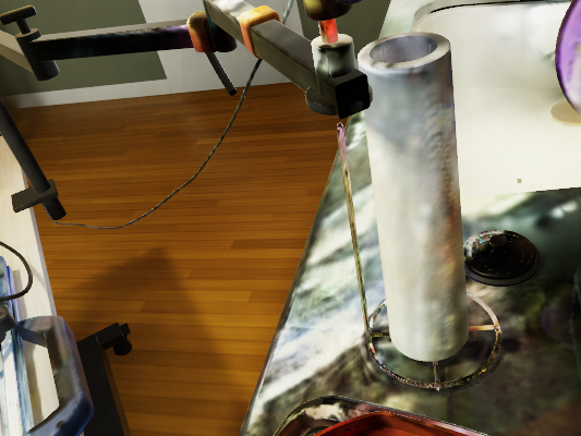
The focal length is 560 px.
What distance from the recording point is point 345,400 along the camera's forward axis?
11.34 inches

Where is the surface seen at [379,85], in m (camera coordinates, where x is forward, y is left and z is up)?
(0.359, -0.058, 0.086)

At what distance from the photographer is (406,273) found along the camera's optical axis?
1.470 ft

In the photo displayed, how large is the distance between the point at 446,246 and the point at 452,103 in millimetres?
115

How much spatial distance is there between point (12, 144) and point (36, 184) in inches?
3.77

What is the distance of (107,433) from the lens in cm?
141.9

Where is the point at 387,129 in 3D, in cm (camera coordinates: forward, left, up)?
(37.6, -6.6, 6.0)

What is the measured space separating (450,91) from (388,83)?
47mm

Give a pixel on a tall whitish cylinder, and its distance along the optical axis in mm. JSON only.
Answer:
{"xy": [400, 144], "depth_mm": 378}

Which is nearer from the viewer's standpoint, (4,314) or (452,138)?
(452,138)

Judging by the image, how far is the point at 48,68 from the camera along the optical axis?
571mm

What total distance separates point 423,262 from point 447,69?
15.3 cm

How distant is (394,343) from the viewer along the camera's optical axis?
52.4 cm

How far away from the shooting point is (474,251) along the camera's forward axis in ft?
1.977

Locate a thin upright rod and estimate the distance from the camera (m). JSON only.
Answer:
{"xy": [355, 245], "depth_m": 0.469}

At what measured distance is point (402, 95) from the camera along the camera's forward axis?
0.356 metres

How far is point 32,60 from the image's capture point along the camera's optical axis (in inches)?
22.16

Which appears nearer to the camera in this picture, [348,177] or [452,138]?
[452,138]
